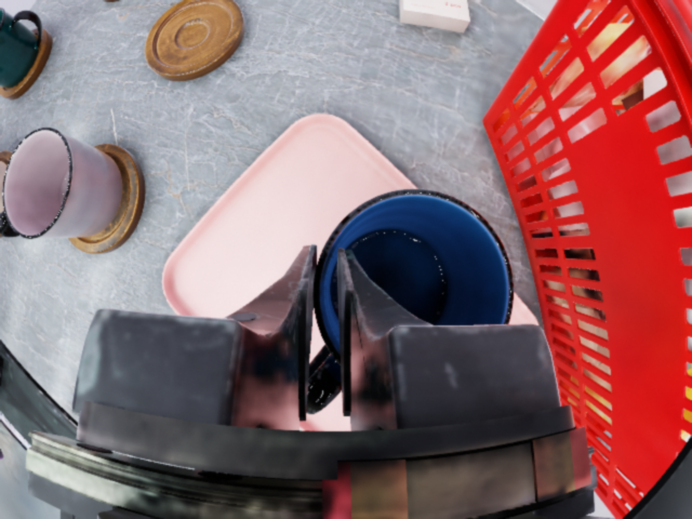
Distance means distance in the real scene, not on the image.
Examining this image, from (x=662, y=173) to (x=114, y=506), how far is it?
0.205 m

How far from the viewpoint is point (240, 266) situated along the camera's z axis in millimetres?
282

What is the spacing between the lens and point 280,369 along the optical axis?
0.216 feet

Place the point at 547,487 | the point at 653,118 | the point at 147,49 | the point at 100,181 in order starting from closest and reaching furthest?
1. the point at 547,487
2. the point at 653,118
3. the point at 100,181
4. the point at 147,49

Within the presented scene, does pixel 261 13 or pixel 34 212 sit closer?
pixel 34 212

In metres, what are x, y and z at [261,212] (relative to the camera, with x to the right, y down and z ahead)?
(-0.072, -0.040, 0.282)

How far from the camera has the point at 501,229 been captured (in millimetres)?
293

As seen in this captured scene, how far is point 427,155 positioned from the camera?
0.952 feet

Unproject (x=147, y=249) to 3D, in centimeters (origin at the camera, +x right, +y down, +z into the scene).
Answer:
(-18.6, -1.0, 28.2)

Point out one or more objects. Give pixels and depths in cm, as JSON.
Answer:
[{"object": "brown coaster", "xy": [173, 53], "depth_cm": 27.1}, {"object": "grey cup", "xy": [52, 176], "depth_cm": 23.7}, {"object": "red basket", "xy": [641, 324], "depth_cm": 14.6}]

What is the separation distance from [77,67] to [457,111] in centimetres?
44.0

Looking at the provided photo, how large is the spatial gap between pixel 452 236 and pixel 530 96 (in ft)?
0.409

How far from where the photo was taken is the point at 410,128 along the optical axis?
289mm

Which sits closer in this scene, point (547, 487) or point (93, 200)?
point (547, 487)

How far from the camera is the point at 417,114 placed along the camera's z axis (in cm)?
28.9

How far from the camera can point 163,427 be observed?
2.8cm

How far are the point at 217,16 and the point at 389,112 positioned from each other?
0.208 metres

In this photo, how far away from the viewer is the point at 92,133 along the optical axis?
27.8 cm
